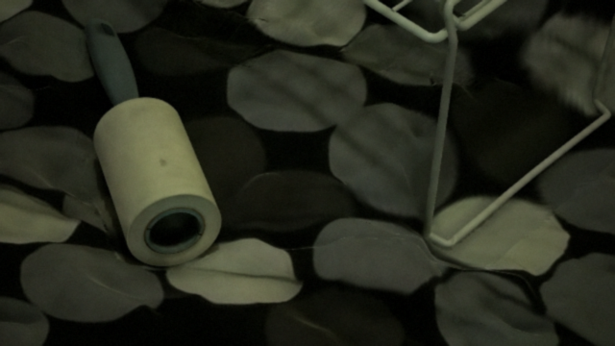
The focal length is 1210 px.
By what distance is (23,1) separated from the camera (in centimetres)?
92.3

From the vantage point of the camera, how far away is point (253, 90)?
0.880 meters

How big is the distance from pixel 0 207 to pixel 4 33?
0.184 m

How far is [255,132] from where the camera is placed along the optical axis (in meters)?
0.849

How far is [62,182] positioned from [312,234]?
7.14 inches

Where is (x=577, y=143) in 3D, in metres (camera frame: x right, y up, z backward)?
(0.206, 0.022, -0.922)

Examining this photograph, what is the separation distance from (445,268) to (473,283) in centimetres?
2.0

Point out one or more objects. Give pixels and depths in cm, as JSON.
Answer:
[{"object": "white lint roller", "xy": [177, 205], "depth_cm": 74.5}, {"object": "white wire shelf rack", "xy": [442, 120], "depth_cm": 76.3}]

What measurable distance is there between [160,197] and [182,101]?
14.9 cm

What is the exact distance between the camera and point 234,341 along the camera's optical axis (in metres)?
0.732

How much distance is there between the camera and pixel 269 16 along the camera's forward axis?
94.6 cm

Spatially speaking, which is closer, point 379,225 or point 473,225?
point 379,225

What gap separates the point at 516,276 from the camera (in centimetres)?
77.4

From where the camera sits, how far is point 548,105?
93.4cm

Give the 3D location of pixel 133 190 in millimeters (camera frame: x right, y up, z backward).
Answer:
(-108, -11, -752)

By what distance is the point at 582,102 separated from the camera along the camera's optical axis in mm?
946

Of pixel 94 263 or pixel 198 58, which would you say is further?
pixel 198 58

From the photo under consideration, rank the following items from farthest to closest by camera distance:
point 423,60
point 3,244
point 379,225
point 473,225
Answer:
point 423,60 > point 473,225 > point 379,225 > point 3,244
